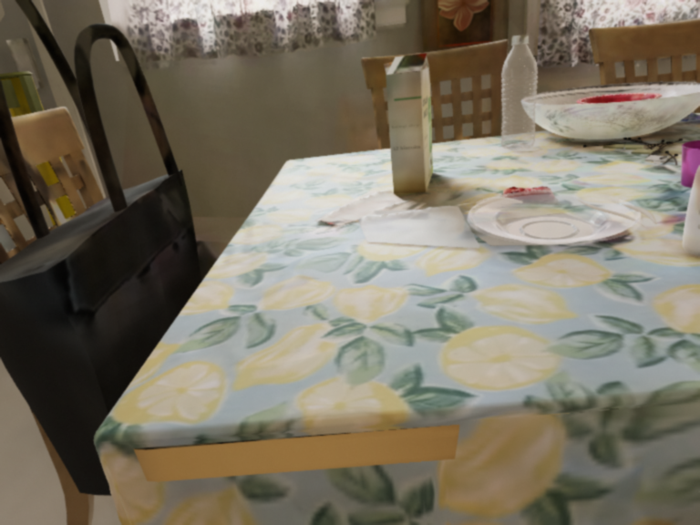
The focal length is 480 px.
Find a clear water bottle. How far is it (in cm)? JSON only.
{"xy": [519, 113], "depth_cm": 88.6}
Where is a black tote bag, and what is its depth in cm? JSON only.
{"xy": [120, 283], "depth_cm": 61.3}
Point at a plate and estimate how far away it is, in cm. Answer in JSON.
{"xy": [576, 224], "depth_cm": 52.1}
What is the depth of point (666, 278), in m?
0.40
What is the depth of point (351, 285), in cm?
45.6
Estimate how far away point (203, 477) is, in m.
0.30
